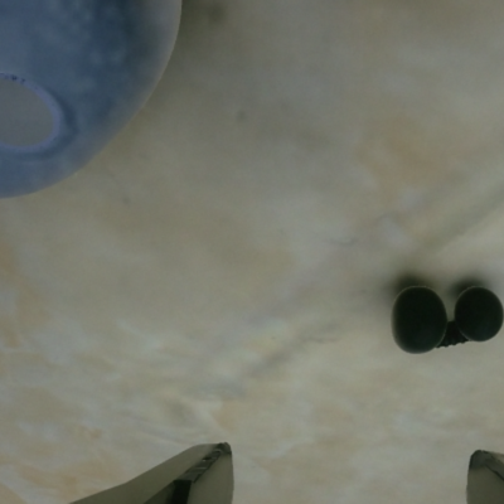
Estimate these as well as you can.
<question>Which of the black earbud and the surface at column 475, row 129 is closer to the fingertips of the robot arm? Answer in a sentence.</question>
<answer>The black earbud is closer.</answer>
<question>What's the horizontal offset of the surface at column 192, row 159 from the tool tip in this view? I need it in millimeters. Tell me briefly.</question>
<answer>33 mm left, approximately.</answer>
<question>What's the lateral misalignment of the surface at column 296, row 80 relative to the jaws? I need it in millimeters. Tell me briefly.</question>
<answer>Around 10 mm left.</answer>
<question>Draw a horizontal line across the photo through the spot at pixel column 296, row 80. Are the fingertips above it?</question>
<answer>No.</answer>
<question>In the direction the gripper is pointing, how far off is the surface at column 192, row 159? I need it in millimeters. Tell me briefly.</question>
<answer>Estimated 45 mm.</answer>
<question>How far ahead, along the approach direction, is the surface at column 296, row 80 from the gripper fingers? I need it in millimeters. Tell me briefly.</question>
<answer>40 mm along the approach axis.</answer>
